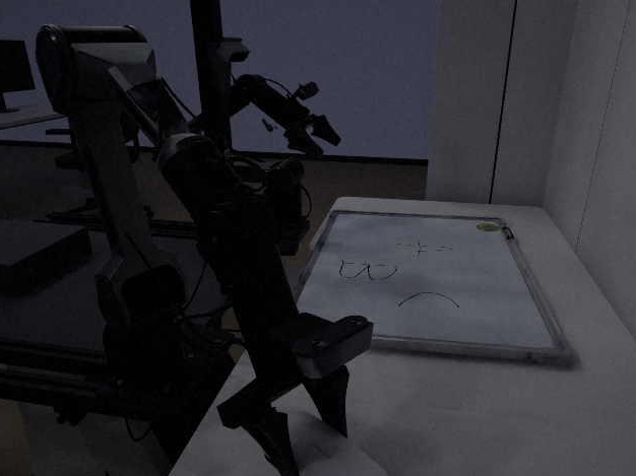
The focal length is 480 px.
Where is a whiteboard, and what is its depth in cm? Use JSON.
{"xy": [473, 310], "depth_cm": 80.3}
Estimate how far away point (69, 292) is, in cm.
94.9
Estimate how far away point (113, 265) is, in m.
0.57
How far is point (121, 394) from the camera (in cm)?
63.3
